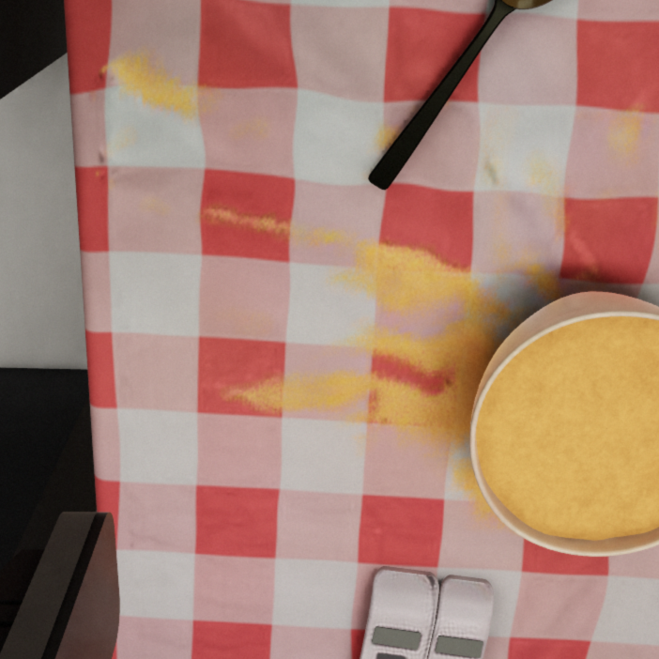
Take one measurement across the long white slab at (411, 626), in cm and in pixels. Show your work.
Physical size: about 6.2 cm
Opposite edges: (367, 621), (488, 637)
Apparent size = sqrt((488 - 367)^2 + (637 - 621)^2) = 122 px
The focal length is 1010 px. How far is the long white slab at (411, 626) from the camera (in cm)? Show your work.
Depth = focal length * physical size / apparent size = 1010 * 6.2 / 122 = 51.3 cm
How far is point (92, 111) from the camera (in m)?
0.444
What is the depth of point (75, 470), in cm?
100.7
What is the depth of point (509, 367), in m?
0.432
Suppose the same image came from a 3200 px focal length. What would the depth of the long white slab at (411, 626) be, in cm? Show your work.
Depth = focal length * physical size / apparent size = 3200 * 6.2 / 122 = 162.6 cm
